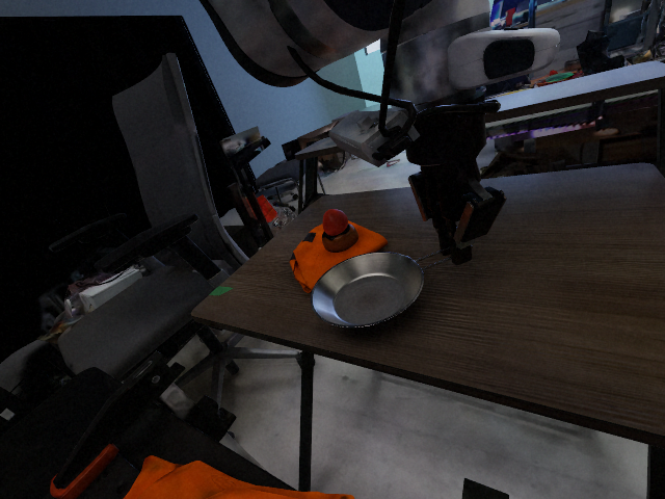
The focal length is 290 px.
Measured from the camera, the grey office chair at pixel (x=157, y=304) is 941 mm away.
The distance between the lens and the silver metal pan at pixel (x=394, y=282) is 366 mm.
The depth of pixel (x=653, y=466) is 421 mm.
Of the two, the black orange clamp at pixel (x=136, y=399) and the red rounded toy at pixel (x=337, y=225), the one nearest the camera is the black orange clamp.
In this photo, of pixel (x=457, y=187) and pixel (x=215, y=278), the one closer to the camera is pixel (x=457, y=187).
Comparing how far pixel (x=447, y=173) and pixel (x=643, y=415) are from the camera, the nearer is pixel (x=643, y=415).
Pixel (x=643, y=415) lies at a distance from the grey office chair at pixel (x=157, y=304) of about 1083 mm.
